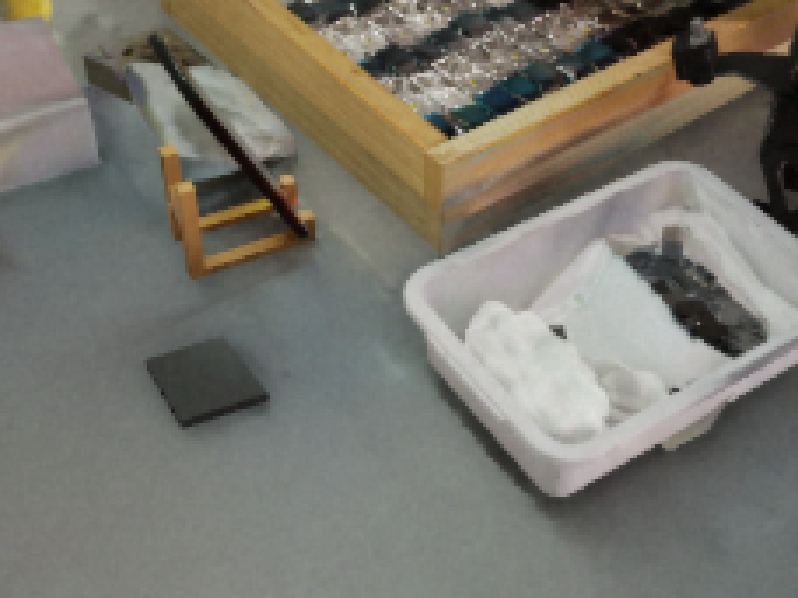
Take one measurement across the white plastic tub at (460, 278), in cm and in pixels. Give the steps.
Real size ≈ 15.8 cm
Edges: (570, 203), (696, 419)
Apparent size = √((696 - 570)² + (419 - 203)²) = 250 px
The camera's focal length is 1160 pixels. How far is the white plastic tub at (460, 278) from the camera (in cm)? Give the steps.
Depth = focal length · real size / apparent size = 1160 · 15.8 / 250 = 73.3 cm
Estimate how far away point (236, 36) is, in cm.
90.9
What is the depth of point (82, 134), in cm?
83.1
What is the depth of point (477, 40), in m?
0.876
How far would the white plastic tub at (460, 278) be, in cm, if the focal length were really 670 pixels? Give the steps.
Depth = focal length · real size / apparent size = 670 · 15.8 / 250 = 42.3 cm
